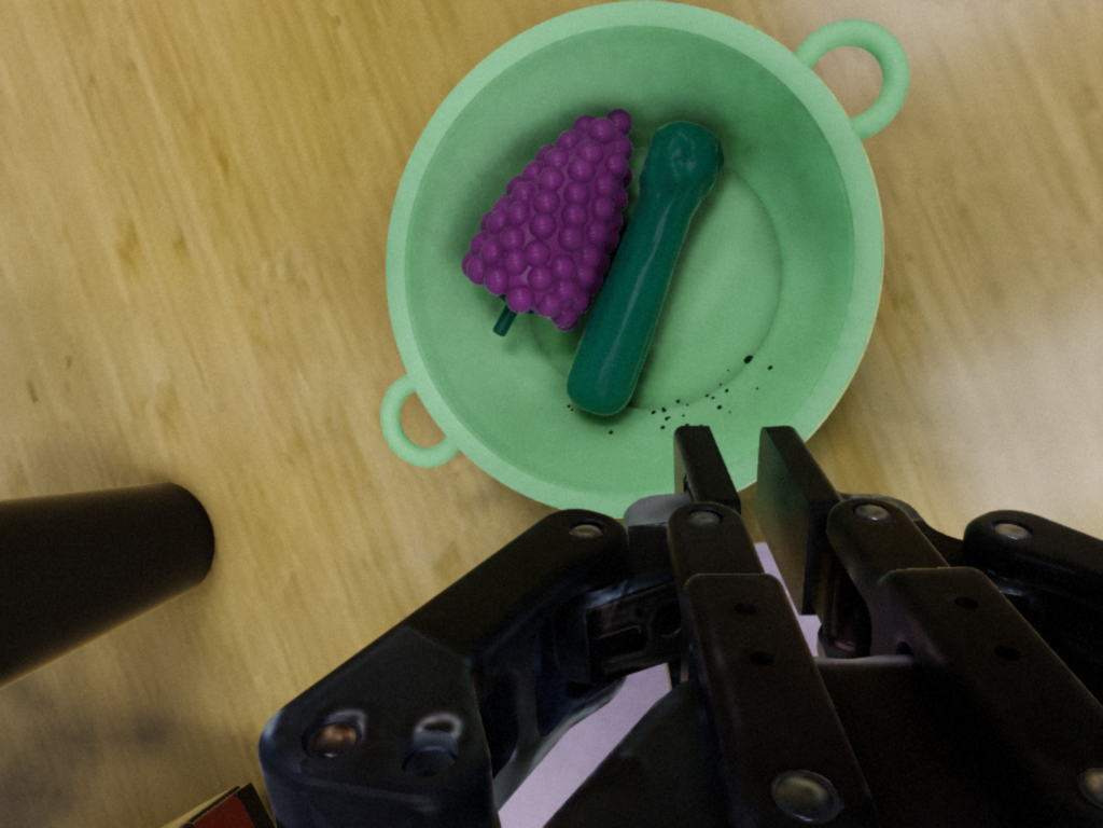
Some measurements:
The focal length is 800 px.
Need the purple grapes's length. about 8.5 centimetres
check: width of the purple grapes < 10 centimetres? yes
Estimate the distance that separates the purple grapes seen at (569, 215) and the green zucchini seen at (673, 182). about 3.6 centimetres
